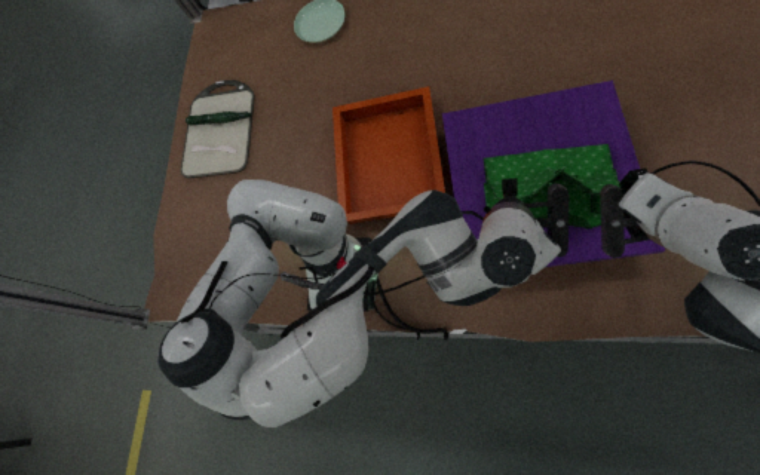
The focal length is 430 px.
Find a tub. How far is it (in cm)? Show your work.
Location: (382, 150)
Opposite edges: (335, 163), (437, 147)
Size in the image = sqrt((437 - 335)^2 + (163 - 147)^2) = 103 px
True size: about 29.3 cm
Distance = focal length * true size / size in the image = 430 * 29.3 / 103 = 122.3 cm
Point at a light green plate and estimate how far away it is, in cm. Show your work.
Location: (321, 24)
Opposite edges: (293, 21), (344, 21)
Size in the image = 344 - 293 = 51 px
True size: about 18.1 cm
Distance = focal length * true size / size in the image = 430 * 18.1 / 51 = 152.6 cm
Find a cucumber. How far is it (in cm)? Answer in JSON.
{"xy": [201, 119], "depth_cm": 143.0}
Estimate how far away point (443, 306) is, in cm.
109.9
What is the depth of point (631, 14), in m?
1.240
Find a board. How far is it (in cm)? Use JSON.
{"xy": [554, 122], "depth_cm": 109.3}
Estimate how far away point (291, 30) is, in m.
1.515
